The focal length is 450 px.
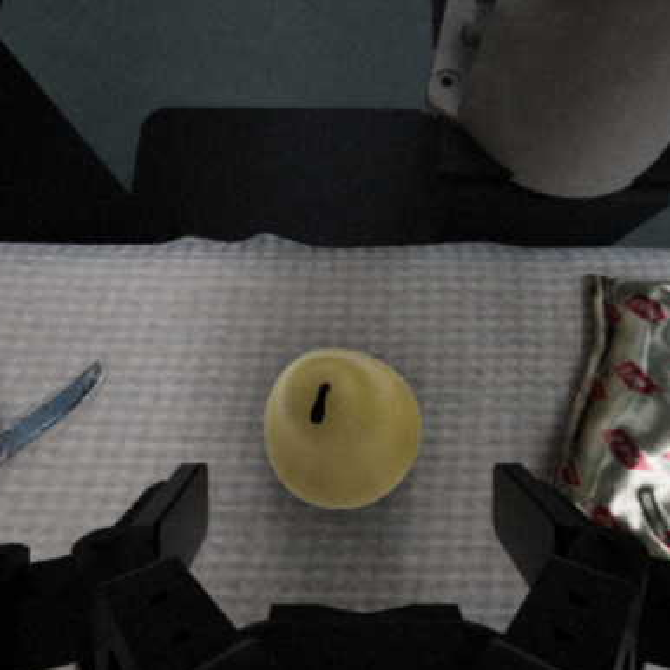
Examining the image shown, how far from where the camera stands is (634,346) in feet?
0.779

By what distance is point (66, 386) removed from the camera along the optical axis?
25.9 cm

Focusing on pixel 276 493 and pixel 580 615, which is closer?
pixel 580 615

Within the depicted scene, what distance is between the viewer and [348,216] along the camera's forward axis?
2.967ft

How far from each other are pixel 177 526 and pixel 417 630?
64 mm

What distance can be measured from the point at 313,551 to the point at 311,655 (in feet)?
0.617

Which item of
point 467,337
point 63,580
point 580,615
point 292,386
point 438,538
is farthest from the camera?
point 467,337

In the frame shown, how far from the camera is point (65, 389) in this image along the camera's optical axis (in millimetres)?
256

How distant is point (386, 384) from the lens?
0.195 m

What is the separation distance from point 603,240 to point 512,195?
0.361ft

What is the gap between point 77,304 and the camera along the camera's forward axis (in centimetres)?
26.9

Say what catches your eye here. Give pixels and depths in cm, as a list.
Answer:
- silver knife (49, 410): 25.4 cm
- yellow fruit (365, 424): 17.0 cm

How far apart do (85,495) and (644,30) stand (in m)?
0.351

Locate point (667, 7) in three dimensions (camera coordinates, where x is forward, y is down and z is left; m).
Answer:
(0.173, -0.134, -0.136)

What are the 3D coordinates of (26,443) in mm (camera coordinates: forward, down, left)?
(250, 59, 170)

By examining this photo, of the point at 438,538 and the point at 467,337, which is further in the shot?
the point at 467,337

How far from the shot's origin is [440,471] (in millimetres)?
250

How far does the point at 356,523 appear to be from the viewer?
244 mm
